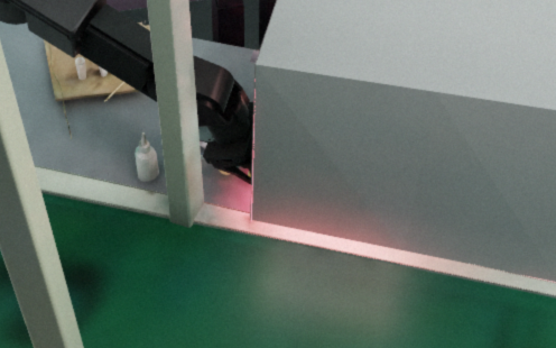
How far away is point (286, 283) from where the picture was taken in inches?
78.97

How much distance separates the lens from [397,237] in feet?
6.594

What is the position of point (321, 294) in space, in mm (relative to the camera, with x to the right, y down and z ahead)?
(61, 171, 1996)

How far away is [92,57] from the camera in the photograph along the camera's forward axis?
1.972m

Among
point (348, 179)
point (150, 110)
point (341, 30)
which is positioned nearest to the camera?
point (341, 30)

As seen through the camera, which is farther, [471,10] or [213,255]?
[213,255]

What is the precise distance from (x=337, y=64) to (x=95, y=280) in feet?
1.655

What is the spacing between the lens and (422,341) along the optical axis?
195.6 cm

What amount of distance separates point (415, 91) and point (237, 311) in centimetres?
44.0

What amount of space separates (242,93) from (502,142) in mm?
404

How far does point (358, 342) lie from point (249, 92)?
46.3 cm

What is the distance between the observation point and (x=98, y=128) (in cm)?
215.2

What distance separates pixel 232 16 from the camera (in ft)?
8.723

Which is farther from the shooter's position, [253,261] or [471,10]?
[253,261]

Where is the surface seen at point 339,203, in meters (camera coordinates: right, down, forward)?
(0.085, 0.042, 1.971)

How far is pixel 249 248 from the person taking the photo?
6.687ft

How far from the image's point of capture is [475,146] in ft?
5.919
